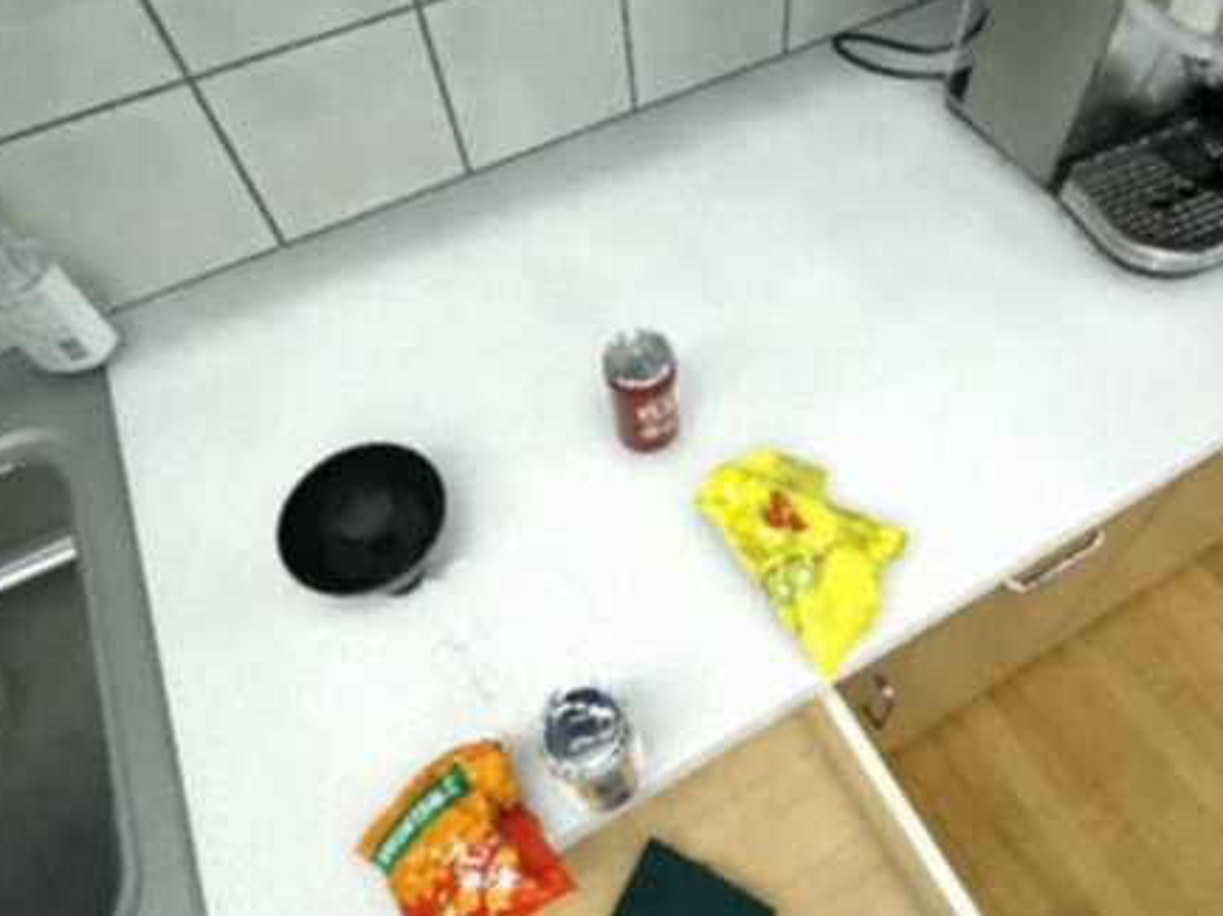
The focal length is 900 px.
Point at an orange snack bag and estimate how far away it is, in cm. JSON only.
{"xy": [449, 835], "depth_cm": 54.2}
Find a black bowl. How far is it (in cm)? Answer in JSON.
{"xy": [379, 505], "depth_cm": 71.2}
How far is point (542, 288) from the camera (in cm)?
87.1
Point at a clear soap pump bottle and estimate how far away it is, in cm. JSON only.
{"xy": [71, 328], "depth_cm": 79.1}
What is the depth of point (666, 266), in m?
0.882
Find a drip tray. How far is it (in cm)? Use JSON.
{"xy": [1159, 226], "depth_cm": 81.9}
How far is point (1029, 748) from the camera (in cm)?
139.4
